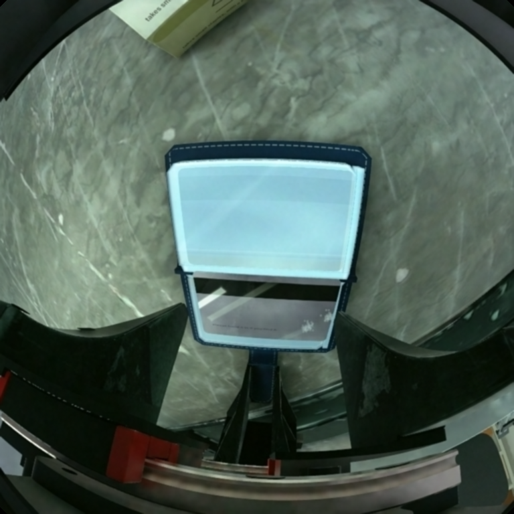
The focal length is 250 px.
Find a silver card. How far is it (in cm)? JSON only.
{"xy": [275, 316], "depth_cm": 15.2}
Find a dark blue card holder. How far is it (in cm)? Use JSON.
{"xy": [320, 203], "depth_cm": 11.1}
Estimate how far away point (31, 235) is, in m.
0.156
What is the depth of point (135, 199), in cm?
13.4
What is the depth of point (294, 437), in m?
0.183
